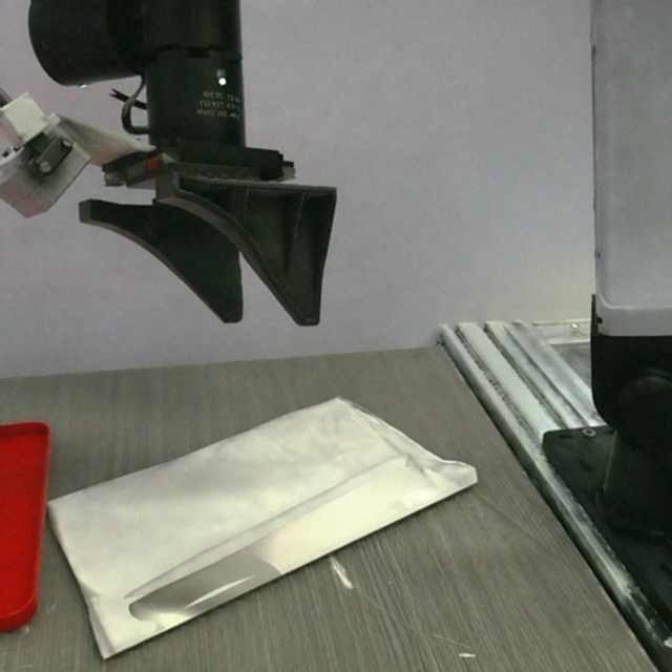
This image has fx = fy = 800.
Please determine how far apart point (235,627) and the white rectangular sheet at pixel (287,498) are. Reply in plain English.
Point (235,627) and the white rectangular sheet at pixel (287,498) are 107 mm apart.

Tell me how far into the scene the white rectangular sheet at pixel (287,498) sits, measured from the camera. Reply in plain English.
The white rectangular sheet at pixel (287,498) is at a depth of 533 mm.

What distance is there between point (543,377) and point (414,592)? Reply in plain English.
The straight-line distance between point (543,377) and point (414,592) is 298 mm.

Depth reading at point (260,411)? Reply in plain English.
The estimated depth of point (260,411) from the camera is 644 mm.

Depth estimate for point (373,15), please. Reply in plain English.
Point (373,15) is at a depth of 656 mm.

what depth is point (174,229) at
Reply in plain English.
Point (174,229) appears at a camera distance of 506 mm.

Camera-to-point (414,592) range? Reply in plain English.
From the viewpoint of this photo, point (414,592) is 468 mm away.

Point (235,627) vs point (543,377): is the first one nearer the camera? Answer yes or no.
yes

